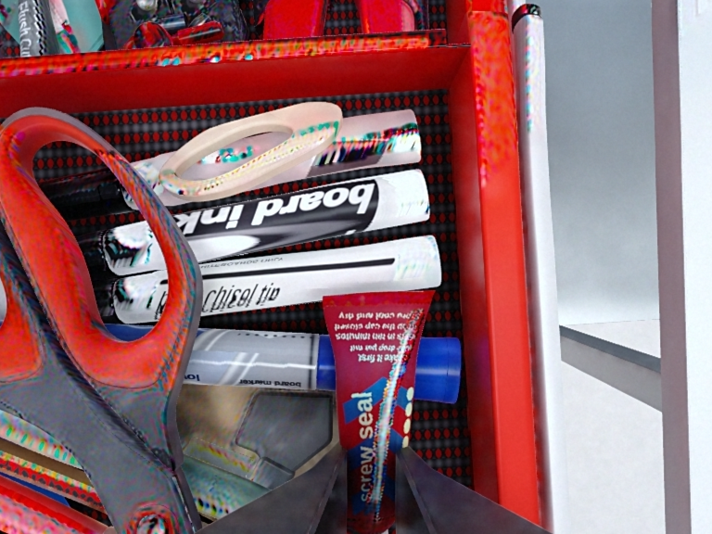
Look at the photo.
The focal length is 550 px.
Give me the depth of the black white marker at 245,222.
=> 0.149 meters
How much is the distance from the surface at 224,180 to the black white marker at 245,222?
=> 0.014 meters
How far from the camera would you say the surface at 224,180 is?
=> 0.140 meters
